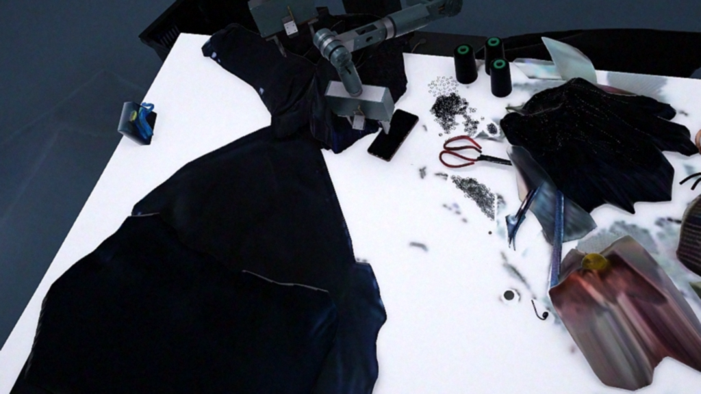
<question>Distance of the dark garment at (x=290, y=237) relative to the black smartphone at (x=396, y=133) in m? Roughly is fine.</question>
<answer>0.4 metres.</answer>
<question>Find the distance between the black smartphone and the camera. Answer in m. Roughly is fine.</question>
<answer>1.8 metres.</answer>
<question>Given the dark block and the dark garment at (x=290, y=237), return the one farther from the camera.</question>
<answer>The dark block.</answer>
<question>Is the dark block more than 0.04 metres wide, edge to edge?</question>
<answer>Yes.</answer>
